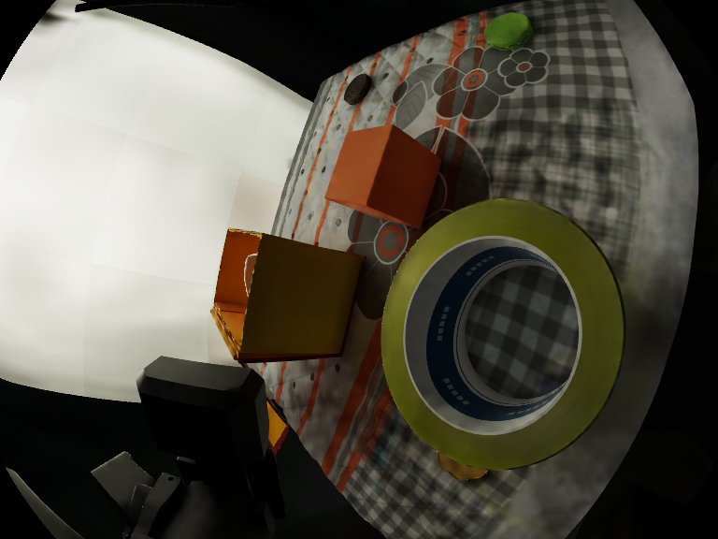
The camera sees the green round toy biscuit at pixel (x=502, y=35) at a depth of 15 cm.
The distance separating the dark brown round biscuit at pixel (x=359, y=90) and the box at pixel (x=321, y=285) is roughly 25 cm.
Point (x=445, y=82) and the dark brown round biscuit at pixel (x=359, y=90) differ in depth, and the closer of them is point (x=445, y=82).
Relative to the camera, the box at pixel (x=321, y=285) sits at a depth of 23 cm.
